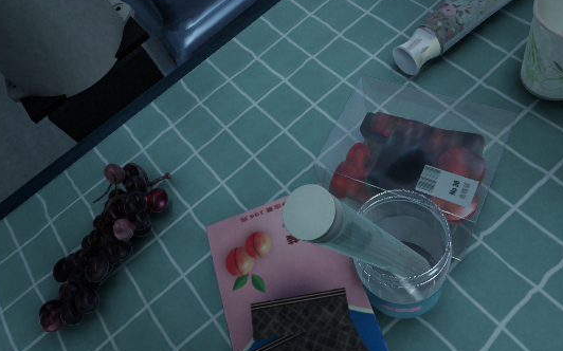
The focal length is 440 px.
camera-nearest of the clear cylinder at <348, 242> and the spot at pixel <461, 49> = The clear cylinder at <348, 242>
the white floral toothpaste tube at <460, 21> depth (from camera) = 0.397 m
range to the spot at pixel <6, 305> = 0.410 m
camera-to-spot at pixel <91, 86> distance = 0.523 m
